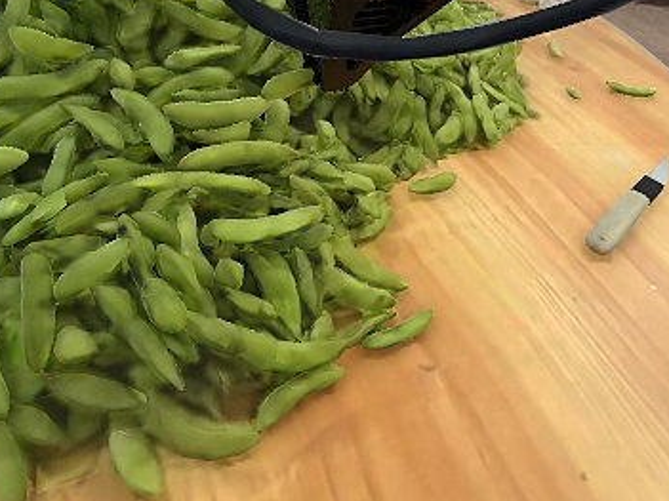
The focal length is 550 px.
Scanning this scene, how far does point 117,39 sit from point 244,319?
0.575 ft

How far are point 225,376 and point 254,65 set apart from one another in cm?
17.6

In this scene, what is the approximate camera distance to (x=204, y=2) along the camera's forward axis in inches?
12.78

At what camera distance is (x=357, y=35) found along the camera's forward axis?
11.9 centimetres

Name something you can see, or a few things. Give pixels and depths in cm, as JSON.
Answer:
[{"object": "small knife", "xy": [620, 212], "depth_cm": 34.9}]

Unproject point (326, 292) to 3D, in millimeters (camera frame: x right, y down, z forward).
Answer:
(1, 17, 289)

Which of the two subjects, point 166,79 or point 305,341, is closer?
point 305,341

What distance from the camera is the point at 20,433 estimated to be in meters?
0.256

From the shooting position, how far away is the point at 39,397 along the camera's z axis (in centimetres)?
25.5

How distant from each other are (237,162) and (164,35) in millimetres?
99

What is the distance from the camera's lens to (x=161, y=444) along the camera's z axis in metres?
0.257

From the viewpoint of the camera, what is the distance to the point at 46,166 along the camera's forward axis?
0.309 m

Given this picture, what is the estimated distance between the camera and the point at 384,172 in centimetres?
35.2

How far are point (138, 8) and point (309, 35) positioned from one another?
0.238 meters

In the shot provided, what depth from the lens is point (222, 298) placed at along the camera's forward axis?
10.95 inches

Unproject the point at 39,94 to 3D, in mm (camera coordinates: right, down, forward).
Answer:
(-136, -81, 309)
